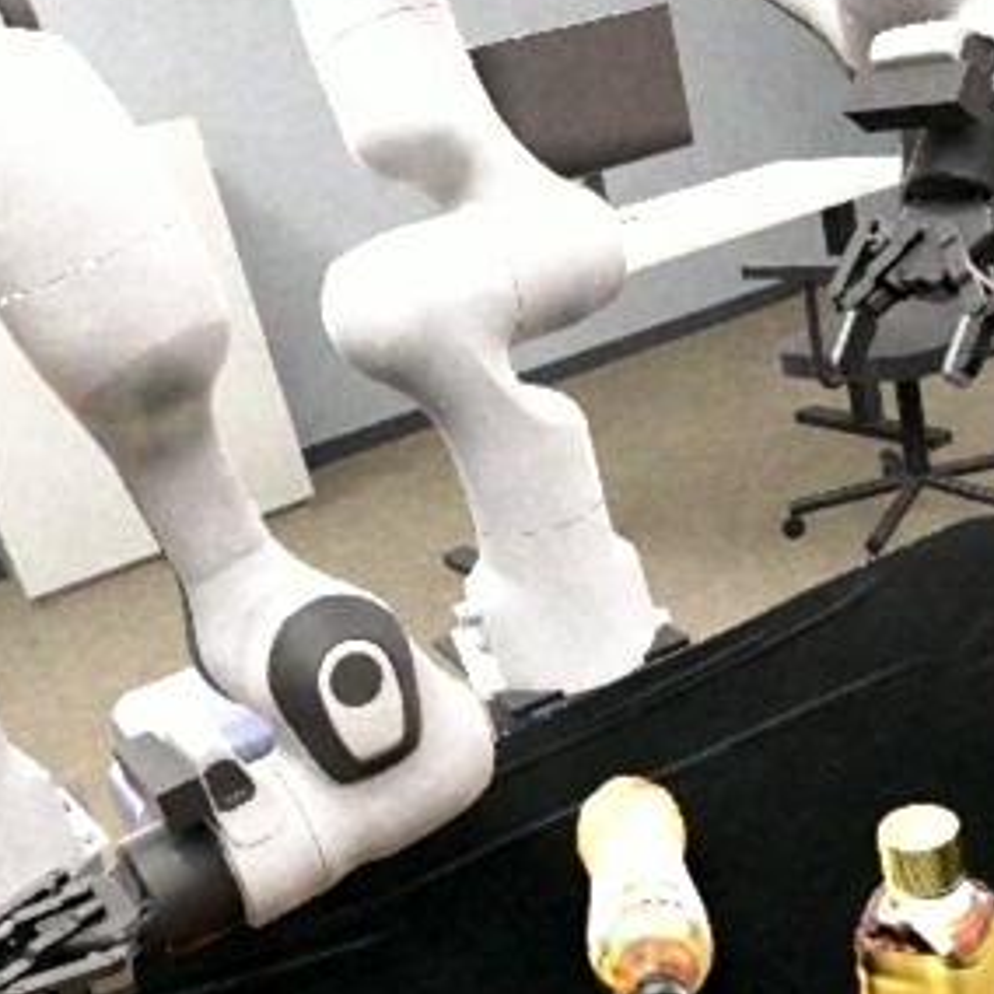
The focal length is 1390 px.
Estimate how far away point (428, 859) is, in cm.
97.1
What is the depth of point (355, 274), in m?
1.007
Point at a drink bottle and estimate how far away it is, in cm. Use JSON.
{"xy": [656, 918], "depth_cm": 74.8}
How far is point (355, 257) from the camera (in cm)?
101.8
